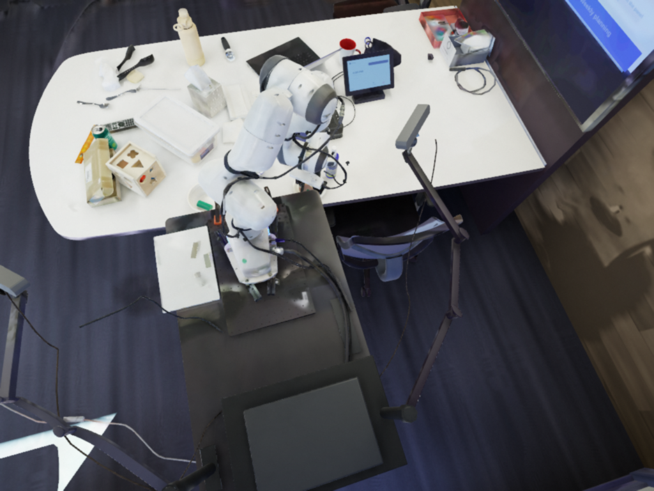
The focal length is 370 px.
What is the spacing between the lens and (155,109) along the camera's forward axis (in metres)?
1.661

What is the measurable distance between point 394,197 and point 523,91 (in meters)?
0.822

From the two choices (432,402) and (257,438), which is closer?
(257,438)

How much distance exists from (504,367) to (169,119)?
7.210ft

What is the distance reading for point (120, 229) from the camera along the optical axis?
1547 mm

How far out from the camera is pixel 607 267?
6.474 feet

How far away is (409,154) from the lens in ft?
3.657

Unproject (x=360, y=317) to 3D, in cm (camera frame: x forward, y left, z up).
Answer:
(222.6, -20.0, -42.9)

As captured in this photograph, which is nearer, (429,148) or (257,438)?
(257,438)

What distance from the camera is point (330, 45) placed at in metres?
2.071

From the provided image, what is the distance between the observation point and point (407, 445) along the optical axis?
1.966 m

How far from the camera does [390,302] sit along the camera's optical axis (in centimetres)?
227.5

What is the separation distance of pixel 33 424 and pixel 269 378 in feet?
5.057

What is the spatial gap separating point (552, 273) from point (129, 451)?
103.08 inches

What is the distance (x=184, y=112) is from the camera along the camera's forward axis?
1664 millimetres

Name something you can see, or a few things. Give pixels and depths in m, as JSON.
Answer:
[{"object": "wooden shape sorter box", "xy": [129, 155], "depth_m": 1.584}, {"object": "black tablet", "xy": [373, 74], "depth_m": 1.846}, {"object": "lidded plastic container", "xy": [174, 121], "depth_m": 1.640}, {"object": "brown cardboard box", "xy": [101, 180], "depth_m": 1.501}, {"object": "white rectangular board", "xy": [178, 277], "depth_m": 1.317}, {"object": "cream water bottle", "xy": [186, 32], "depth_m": 1.766}]

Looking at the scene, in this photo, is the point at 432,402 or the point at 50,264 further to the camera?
the point at 50,264

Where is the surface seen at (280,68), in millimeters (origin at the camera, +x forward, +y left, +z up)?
(932, 116, 441)
